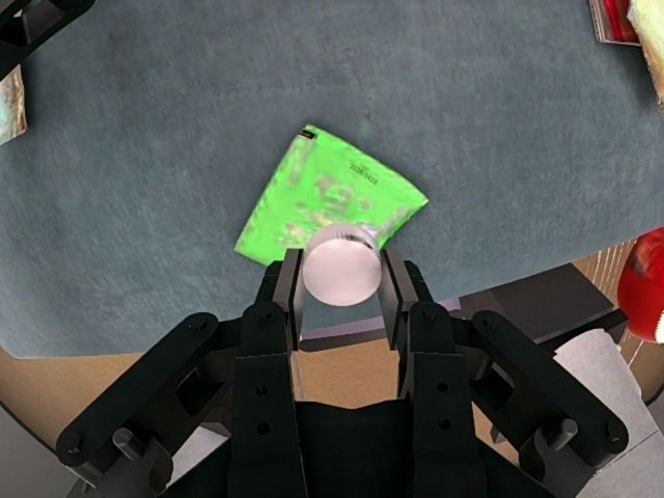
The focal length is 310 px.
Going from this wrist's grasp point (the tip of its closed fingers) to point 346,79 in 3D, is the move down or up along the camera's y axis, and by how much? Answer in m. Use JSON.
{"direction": "up", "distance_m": 0.109}

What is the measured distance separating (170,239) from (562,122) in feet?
0.99

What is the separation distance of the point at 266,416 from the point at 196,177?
17.4 centimetres

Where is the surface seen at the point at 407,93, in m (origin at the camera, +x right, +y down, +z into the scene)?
(0.044, -0.092, 0.162)

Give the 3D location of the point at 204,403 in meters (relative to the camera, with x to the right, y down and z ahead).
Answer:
(-0.037, 0.045, 0.076)

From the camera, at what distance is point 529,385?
60mm

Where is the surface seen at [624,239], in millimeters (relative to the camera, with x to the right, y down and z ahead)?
(293, -10, 208)

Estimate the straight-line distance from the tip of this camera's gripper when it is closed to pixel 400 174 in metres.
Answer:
0.09

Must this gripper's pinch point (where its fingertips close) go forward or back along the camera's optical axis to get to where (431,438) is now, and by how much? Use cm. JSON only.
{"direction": "back", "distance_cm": 7.8}

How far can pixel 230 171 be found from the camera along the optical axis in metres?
0.18

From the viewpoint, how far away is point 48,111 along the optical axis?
15.0 centimetres

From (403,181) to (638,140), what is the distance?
9.26 inches

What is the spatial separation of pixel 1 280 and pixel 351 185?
0.45 m

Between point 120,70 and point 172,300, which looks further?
point 172,300

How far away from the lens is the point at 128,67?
0.14m

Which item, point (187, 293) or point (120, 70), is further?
point (187, 293)

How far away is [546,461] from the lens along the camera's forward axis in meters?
0.04

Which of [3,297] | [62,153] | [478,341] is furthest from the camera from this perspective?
[3,297]

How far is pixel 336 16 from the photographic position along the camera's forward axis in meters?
0.14

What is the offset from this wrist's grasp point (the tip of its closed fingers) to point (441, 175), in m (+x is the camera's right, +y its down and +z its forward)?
(0.067, -0.058, 0.063)

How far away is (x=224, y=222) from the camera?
20.0cm

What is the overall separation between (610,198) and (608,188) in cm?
1.2

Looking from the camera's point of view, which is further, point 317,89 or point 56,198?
point 56,198

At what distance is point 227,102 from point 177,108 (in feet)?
0.11

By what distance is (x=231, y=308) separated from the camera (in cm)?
23.6

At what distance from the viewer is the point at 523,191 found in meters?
0.19

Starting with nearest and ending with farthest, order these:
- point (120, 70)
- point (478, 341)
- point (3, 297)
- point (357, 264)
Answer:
point (478, 341) < point (357, 264) < point (120, 70) < point (3, 297)
